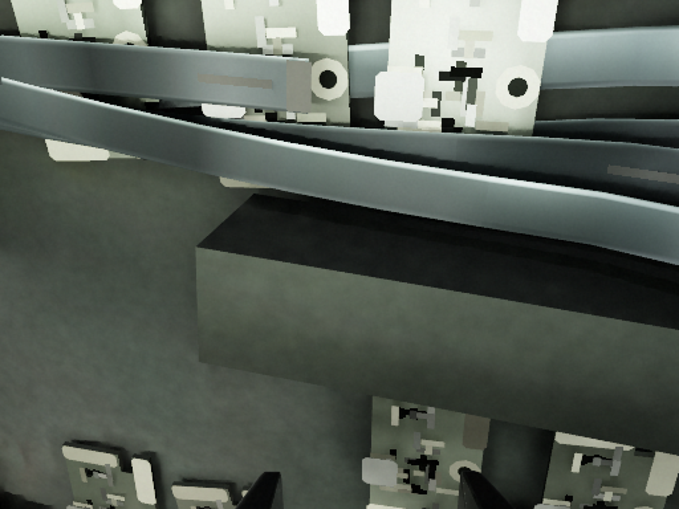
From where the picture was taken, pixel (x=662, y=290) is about 8 centimetres away.
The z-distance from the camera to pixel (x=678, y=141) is 8 centimetres.
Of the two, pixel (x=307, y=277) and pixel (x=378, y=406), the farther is pixel (x=378, y=406).
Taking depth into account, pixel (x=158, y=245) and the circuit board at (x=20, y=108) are 3 centimetres apart.
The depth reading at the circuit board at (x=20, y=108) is 10 centimetres.
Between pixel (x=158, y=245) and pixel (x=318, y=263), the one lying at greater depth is pixel (x=158, y=245).
